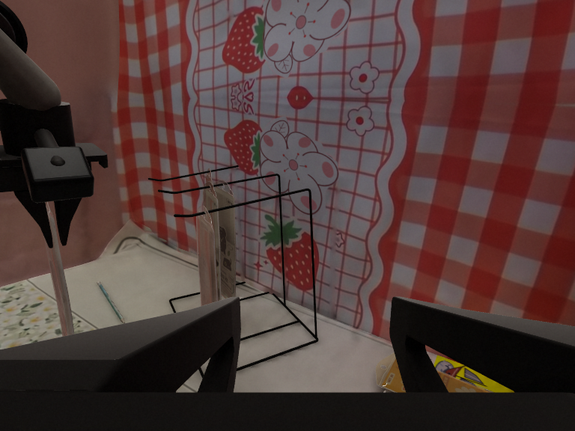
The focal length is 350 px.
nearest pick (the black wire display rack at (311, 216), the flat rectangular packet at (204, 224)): the flat rectangular packet
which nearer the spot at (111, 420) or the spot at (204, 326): the spot at (111, 420)
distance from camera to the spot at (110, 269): 0.858 m
